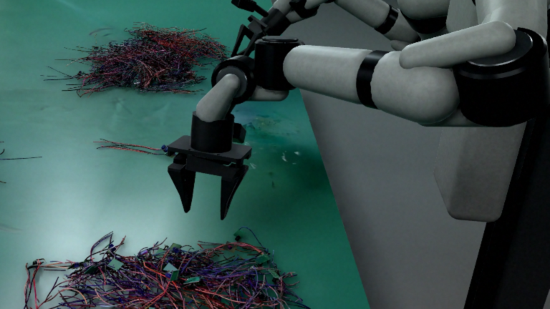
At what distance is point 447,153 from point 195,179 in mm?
477

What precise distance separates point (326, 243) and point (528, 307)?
43.9cm

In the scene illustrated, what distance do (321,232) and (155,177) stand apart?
0.355 metres

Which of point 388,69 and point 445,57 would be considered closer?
point 445,57

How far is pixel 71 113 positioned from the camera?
1.444 metres

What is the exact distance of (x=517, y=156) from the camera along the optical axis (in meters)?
1.020

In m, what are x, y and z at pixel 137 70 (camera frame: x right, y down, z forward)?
(-0.367, -0.224, 1.640)

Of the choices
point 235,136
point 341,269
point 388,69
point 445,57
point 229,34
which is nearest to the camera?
point 445,57

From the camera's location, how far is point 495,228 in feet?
3.769

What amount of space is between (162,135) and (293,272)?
55.0 centimetres

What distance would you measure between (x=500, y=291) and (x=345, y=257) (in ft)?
1.153

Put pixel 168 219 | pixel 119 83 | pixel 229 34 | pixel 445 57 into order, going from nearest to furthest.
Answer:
1. pixel 445 57
2. pixel 168 219
3. pixel 119 83
4. pixel 229 34

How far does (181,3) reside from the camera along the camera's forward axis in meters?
2.459

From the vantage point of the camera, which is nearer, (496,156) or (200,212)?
(496,156)

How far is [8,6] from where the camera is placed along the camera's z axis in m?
2.242

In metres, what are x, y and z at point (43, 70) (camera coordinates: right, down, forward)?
(-0.634, -0.230, 1.684)

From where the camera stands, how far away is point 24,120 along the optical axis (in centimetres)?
139.2

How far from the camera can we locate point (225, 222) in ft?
3.540

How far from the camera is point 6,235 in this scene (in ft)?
3.278

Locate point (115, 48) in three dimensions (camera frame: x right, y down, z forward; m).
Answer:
(-0.461, -0.305, 1.780)

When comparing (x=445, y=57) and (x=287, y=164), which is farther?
(x=287, y=164)

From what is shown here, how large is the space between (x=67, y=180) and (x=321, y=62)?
0.665 meters

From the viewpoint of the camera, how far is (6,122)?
1.375m
